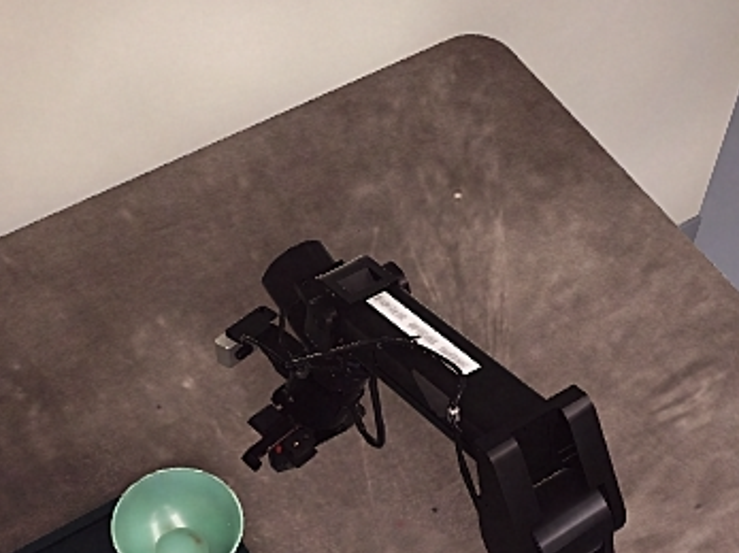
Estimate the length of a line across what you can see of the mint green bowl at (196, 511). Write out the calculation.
Real span ≈ 12.1 cm
Edge pixels: (110, 529), (242, 529)
Apparent span = 242 - 110 = 132 px
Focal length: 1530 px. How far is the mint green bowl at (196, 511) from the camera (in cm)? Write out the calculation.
Distance from the camera = focal length · real span / apparent span = 1530 · 12.1 / 132 = 140.2 cm
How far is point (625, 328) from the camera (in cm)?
161.8
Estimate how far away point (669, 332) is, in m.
1.617
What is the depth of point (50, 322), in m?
1.599
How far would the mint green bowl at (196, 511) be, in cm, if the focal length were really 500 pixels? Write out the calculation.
Distance from the camera = focal length · real span / apparent span = 500 · 12.1 / 132 = 45.8 cm
